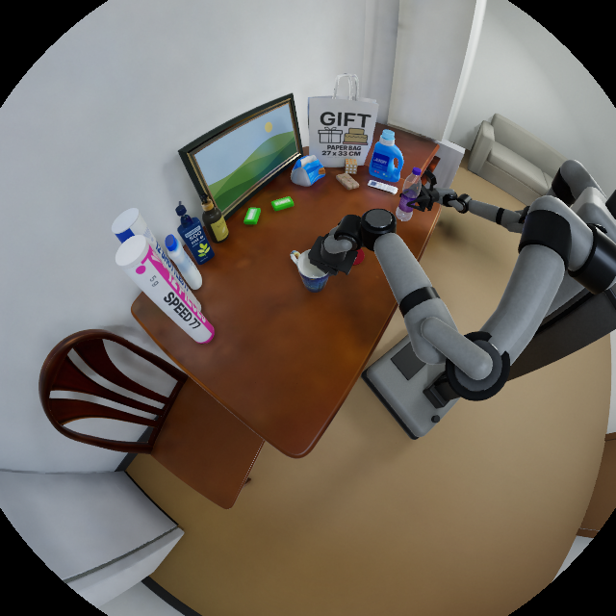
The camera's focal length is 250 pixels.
**Question:** What is the true 3D distance from the white paper gift bag at (341, 135) to the spot at pixel (266, 139)?
Options: 12.9 in | 6.8 in | 3.6 in
**Answer:** 12.9 in

**Question:** From where this photo was taken, how far away is the white pink shuttlecock tube at (187, 319)?
Options: 45.9 in | 98.6 in | 211.5 in | 21.4 in
**Answer:** 21.4 in

**Question:** Find the real distance, not the image one, between the white pink shuttlecock tube at (187, 319) and the dining chair at (204, 444).
Options: 34.5 in | 23.9 in
**Answer:** 23.9 in

**Question:** What's the distance from my viewpoint to the white paper gift bag at (341, 135)?
Options: 9.0 in | 4.5 in | 18.0 in | 36.2 in
**Answer:** 36.2 in

**Question:** Find the depth of the blue detergent bottle at (381, 147).
Options: 19.3 in | 34.8 in
**Answer:** 34.8 in

**Question:** Does the gap between the lens and the spot at pixel (283, 153) exceed 70 in?
Options: Yes | No
**Answer:** No

**Question:** Of the two, the spot at pixel (60, 401) and the spot at pixel (156, 513), which one is farther back?
Options: the spot at pixel (60, 401) | the spot at pixel (156, 513)
**Answer:** the spot at pixel (156, 513)

**Question:** For my depth test, please say which of the spot at pixel (381, 160) and the spot at pixel (394, 380) is the farther object.
Options: the spot at pixel (381, 160) | the spot at pixel (394, 380)
**Answer:** the spot at pixel (394, 380)

